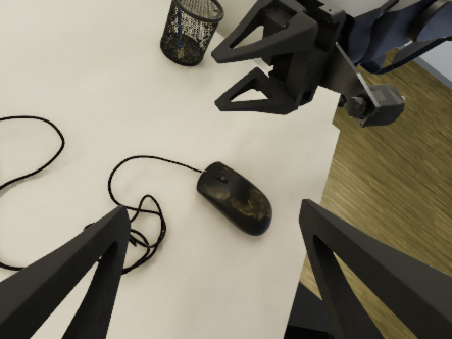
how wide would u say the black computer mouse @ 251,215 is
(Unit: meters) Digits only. 0.057
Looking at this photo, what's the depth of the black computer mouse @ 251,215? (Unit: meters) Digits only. 0.285
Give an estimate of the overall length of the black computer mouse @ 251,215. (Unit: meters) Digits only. 0.109
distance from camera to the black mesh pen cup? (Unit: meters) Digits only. 0.407
